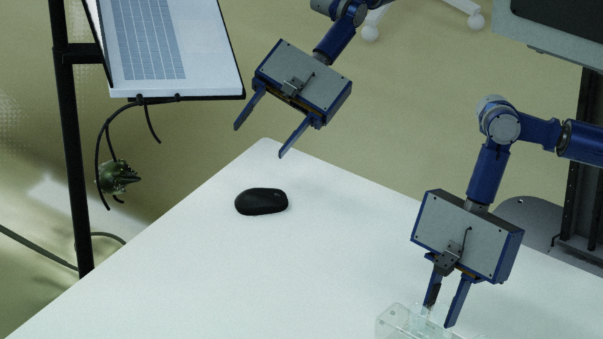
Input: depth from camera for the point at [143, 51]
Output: approximately 255 centimeters
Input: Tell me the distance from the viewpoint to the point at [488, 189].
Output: approximately 203 centimeters
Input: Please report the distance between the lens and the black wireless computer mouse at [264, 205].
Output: approximately 246 centimeters
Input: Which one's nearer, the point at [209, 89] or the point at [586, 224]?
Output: the point at [209, 89]
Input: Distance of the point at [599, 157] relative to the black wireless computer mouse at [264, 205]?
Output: approximately 66 centimeters
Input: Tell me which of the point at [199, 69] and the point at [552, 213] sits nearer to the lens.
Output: the point at [199, 69]
